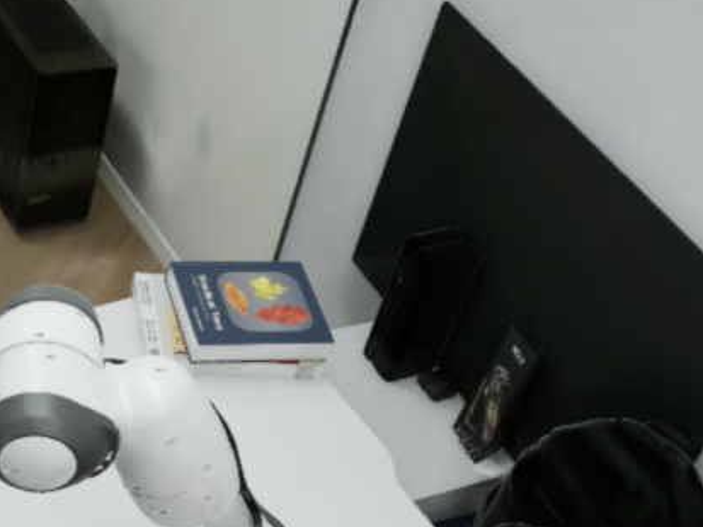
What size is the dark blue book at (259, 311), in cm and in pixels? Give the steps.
Actual span ≈ 24.4 cm
Edge pixels: (175, 313), (321, 310)
Span in pixels = √((321 − 175)² + (313 − 310)²) = 146 px
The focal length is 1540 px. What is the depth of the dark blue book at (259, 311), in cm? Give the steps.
Distance from the camera = focal length × actual span / span in pixels = 1540 × 24.4 / 146 = 257.4 cm
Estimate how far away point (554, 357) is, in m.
2.630
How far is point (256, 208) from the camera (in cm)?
341.3
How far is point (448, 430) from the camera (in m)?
2.810
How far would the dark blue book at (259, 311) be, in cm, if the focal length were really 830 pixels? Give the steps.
Distance from the camera = focal length × actual span / span in pixels = 830 × 24.4 / 146 = 138.7 cm
